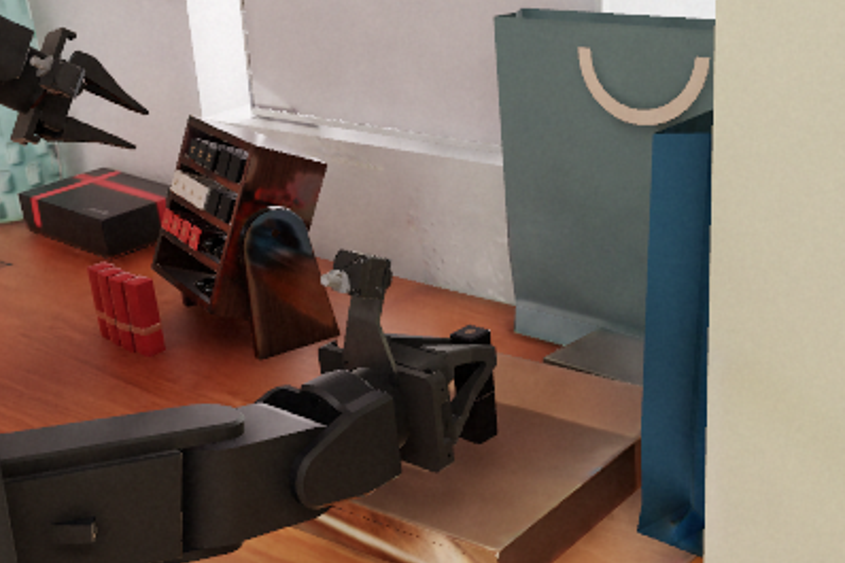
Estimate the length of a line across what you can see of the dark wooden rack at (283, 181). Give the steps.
True size ≈ 16.7 cm
Opposite edges: (239, 318), (285, 144)
Apparent size = √((285 − 239)² + (318 − 144)²) = 180 px
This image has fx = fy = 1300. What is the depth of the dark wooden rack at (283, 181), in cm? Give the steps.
Depth = focal length × true size ÷ apparent size = 1300 × 16.7 ÷ 180 = 120.6 cm
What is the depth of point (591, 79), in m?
1.056
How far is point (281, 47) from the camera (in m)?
1.437
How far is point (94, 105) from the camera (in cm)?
169.5
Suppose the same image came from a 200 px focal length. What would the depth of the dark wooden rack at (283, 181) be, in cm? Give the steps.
Depth = focal length × true size ÷ apparent size = 200 × 16.7 ÷ 180 = 18.6 cm
